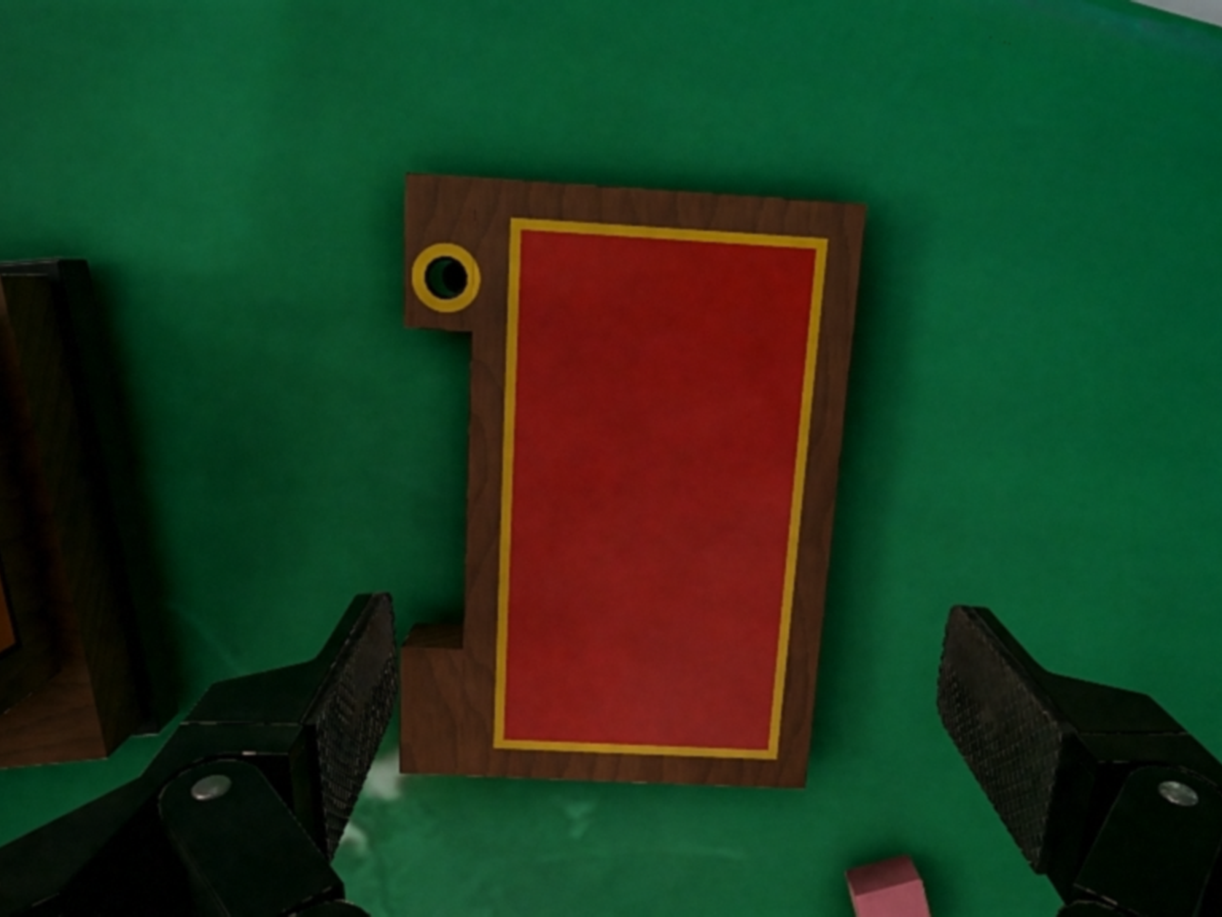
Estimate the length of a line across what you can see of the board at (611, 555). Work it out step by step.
True size ≈ 12.4 cm
Opposite edges: (596, 781), (636, 187)
Apparent size = √((636 - 596)² + (781 - 187)²) = 595 px
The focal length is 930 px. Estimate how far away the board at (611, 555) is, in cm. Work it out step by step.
Depth = focal length · true size / apparent size = 930 · 12.4 / 595 = 19.4 cm
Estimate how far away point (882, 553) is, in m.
0.208
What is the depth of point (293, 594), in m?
0.205
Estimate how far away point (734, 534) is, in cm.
19.1
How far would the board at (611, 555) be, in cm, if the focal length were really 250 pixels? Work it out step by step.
Depth = focal length · true size / apparent size = 250 · 12.4 / 595 = 5.2 cm
